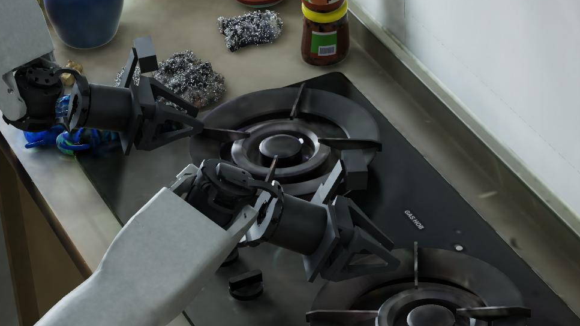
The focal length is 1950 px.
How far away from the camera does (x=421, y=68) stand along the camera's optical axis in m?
2.698

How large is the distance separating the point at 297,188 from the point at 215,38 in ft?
1.537

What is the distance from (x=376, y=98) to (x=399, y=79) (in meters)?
0.048

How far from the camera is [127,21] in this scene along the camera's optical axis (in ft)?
9.614

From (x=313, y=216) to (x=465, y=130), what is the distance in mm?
532

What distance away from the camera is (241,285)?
2.364 meters

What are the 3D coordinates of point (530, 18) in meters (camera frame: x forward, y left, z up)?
(2.364, -0.292, 0.175)

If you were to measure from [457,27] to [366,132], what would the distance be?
0.602ft

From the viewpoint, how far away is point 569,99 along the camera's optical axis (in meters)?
2.333

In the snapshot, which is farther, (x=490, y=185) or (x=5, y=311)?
(x=5, y=311)

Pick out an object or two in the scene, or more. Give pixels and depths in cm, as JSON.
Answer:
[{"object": "sauce jar", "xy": [324, 12], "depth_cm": 274.7}, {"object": "pan support", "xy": [337, 302], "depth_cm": 229.8}, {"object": "blue lidded jar", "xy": [101, 15], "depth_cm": 282.2}]

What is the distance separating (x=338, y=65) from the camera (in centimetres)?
280.3

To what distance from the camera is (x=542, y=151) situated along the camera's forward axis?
96.05 inches

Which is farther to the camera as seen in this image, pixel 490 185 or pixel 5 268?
pixel 5 268

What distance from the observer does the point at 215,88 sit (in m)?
2.738

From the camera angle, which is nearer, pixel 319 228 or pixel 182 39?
pixel 319 228

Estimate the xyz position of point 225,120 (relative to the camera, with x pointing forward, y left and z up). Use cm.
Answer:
(262.0, 8.7, 5.7)

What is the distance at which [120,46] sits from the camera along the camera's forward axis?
2.874 meters
